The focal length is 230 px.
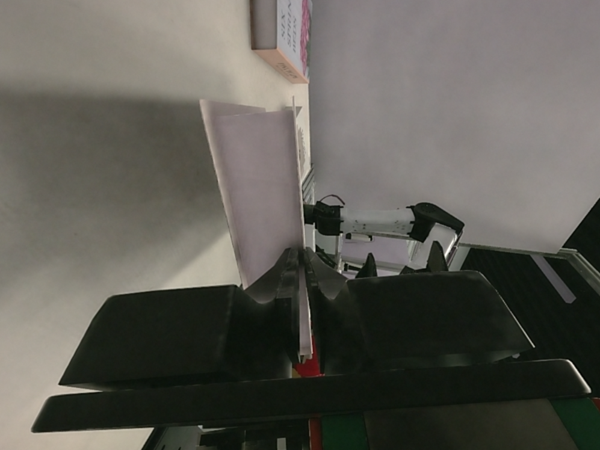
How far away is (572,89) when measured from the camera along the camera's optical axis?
632 mm

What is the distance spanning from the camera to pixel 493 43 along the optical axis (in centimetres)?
62.0

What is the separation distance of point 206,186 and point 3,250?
189 mm

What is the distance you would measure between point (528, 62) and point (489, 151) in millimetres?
237

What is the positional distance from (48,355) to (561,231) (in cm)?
131.0

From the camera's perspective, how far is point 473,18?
23.79 inches

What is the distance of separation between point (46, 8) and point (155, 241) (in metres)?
0.180

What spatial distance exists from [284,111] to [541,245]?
121.4cm

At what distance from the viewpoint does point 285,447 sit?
0.255 ft

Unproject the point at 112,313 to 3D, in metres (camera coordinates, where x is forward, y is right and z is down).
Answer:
(0.033, -0.027, 0.013)

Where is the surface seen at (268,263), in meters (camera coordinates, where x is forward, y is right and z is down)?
(0.148, -0.021, 0.025)

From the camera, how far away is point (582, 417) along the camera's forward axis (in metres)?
0.023

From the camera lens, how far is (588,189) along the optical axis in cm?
75.1

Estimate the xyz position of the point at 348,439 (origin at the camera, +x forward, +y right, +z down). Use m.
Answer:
(0.022, 0.005, 0.020)

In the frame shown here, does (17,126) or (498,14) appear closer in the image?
(17,126)

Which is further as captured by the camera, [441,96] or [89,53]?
[441,96]

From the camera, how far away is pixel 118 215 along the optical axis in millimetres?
197

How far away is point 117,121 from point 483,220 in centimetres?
110.8

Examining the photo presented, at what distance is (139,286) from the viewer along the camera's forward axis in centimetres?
22.6

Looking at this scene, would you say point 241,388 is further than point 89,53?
No

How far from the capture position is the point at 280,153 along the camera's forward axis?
0.119 meters

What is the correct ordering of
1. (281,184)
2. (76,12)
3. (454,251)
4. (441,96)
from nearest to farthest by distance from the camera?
1. (281,184)
2. (76,12)
3. (454,251)
4. (441,96)

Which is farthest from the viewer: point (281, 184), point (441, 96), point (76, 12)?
point (441, 96)
